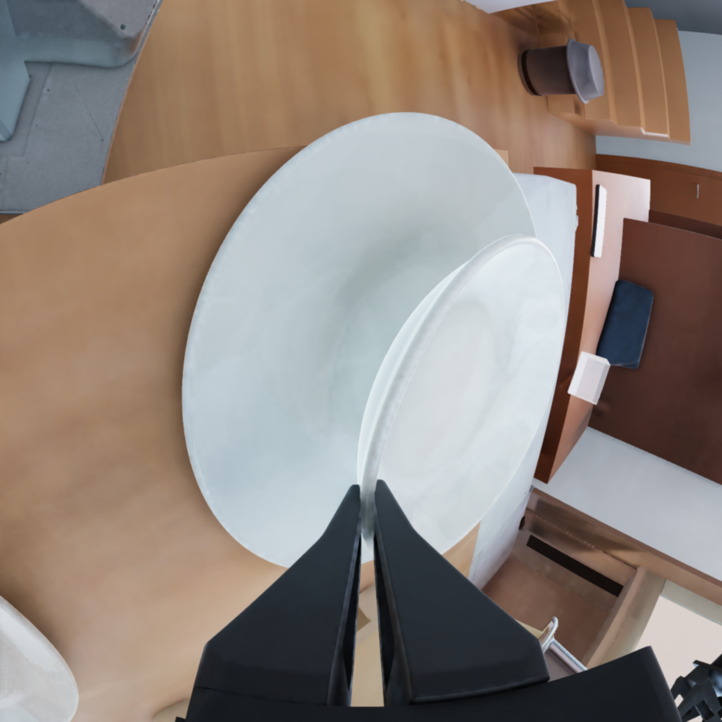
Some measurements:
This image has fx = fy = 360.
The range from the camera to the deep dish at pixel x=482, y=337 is 0.167 metres.
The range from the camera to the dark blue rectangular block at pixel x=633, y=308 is 0.879 metres.
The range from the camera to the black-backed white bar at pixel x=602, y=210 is 0.640 metres.
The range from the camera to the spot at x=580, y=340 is 0.768 metres.
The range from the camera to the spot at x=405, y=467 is 0.156 metres.
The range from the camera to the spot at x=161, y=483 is 0.134 metres.
